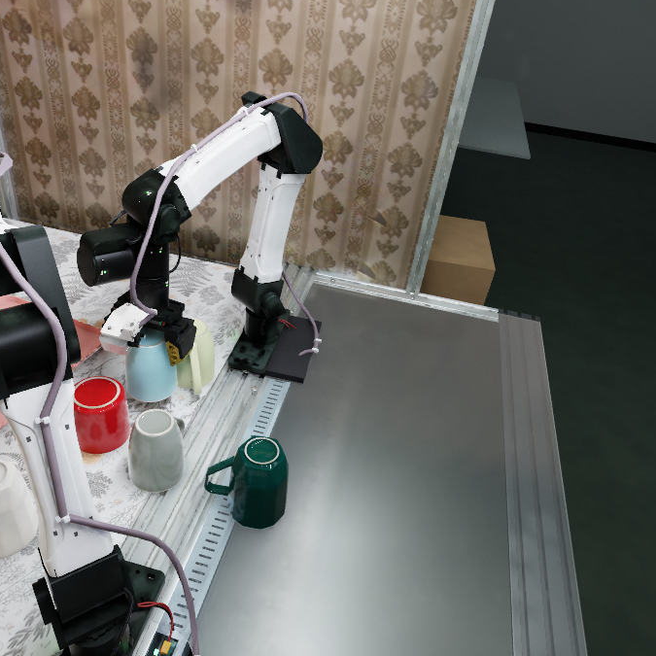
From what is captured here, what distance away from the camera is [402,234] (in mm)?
1308

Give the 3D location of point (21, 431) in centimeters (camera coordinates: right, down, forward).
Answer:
(-26.5, 9.0, 50.0)

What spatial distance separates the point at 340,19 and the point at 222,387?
0.701m

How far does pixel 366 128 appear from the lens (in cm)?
119.6

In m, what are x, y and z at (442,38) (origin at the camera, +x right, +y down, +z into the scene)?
(0.202, -0.516, 1.082)

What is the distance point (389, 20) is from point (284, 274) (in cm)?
49.9

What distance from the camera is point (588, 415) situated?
7.592 feet

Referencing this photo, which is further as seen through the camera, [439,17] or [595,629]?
[595,629]

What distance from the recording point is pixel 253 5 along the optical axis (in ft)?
3.640

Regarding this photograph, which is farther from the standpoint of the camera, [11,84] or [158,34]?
[11,84]

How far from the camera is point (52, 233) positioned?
138.2cm

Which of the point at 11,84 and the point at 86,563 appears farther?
the point at 11,84

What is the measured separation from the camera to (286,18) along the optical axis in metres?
1.112

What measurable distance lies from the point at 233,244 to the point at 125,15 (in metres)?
0.519

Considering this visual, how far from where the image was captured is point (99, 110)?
1284 millimetres

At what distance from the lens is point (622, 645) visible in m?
1.594

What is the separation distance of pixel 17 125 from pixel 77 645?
1.190m
